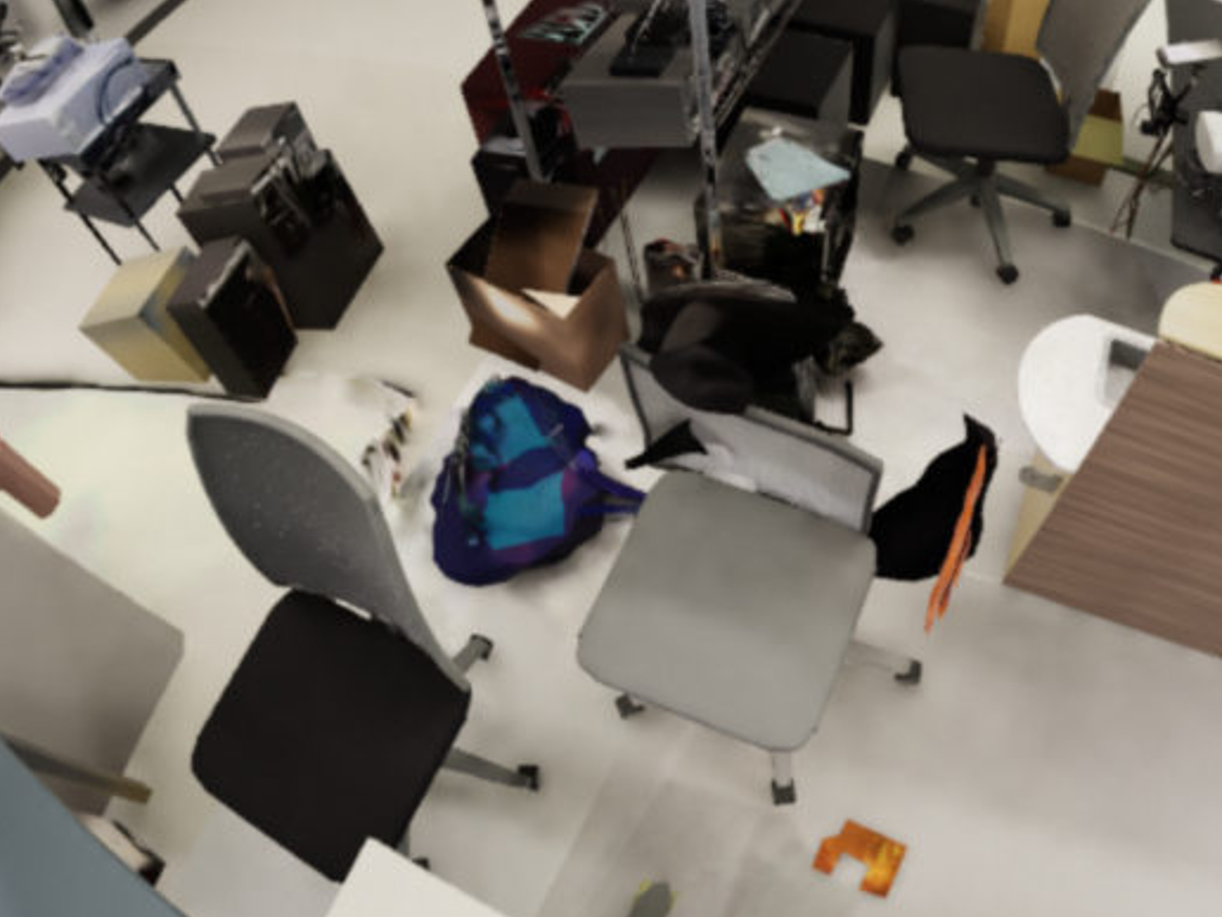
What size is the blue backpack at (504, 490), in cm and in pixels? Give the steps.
Real span ≈ 50.5 cm
Opposite edges: (433, 545), (589, 425)
Apparent span = √((589 - 433)² + (545 - 425)²) = 197 px
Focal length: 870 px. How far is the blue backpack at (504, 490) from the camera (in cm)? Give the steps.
Distance from the camera = focal length × real span / apparent span = 870 × 50.5 / 197 = 223.0 cm
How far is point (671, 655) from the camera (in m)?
1.500
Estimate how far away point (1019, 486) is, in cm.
209.0
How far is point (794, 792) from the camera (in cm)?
173.6
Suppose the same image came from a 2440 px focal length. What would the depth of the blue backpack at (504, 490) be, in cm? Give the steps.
Distance from the camera = focal length × real span / apparent span = 2440 × 50.5 / 197 = 625.5 cm
